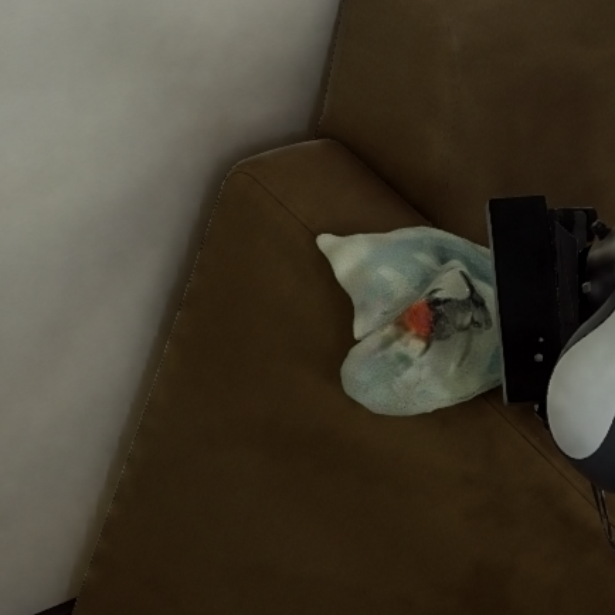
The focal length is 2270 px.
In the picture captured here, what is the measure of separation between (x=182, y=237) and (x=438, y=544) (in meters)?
0.36

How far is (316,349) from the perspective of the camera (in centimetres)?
174.0

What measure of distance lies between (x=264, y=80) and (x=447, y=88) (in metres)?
0.16

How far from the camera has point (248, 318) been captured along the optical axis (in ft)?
5.88

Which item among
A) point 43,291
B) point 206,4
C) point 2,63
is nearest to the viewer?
point 2,63

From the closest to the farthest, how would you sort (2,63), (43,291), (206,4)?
1. (2,63)
2. (206,4)
3. (43,291)

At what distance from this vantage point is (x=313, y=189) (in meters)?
1.75

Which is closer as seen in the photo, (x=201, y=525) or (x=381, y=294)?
(x=381, y=294)

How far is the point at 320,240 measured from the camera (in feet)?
5.47

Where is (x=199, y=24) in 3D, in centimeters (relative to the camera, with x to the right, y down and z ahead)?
(-8.1, -21.1, 169.1)

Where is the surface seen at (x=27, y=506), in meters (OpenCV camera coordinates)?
(-0.246, 0.175, 1.997)

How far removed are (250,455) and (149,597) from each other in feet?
0.73

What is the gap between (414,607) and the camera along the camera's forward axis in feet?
5.67

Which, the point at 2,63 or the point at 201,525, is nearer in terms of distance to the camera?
the point at 2,63

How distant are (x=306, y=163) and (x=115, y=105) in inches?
6.59

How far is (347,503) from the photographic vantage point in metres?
1.76

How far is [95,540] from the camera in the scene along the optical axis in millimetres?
2119

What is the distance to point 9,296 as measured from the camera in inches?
69.55

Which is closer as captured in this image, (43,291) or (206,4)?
(206,4)

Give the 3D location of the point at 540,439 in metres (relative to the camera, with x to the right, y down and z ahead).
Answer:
(0.164, 0.093, 1.600)

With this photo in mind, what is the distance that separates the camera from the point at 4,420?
188.0cm

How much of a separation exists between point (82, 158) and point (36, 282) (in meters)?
0.12

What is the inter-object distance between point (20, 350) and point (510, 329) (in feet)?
1.74
